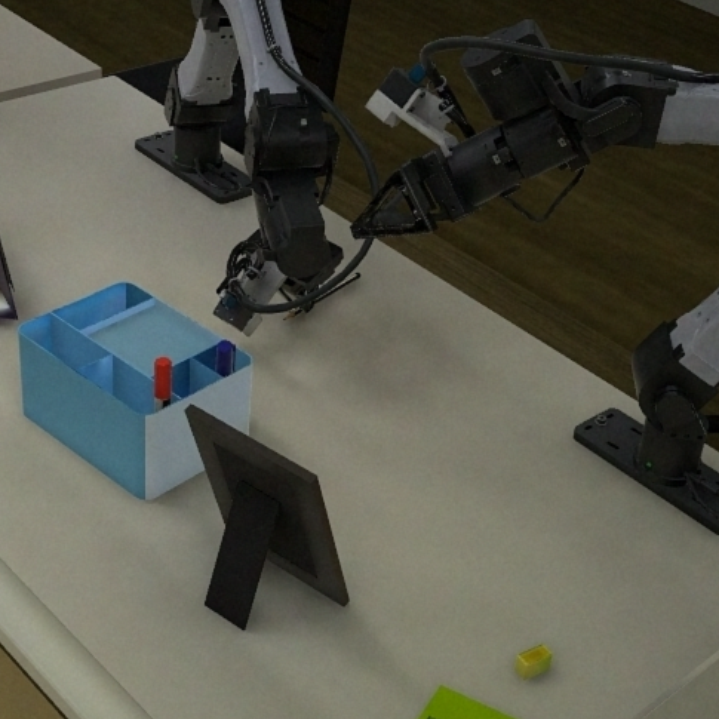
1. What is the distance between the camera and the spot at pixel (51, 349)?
1.47 m.
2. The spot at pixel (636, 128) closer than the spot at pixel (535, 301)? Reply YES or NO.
YES.
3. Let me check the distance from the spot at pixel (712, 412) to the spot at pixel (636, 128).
2.12 m.
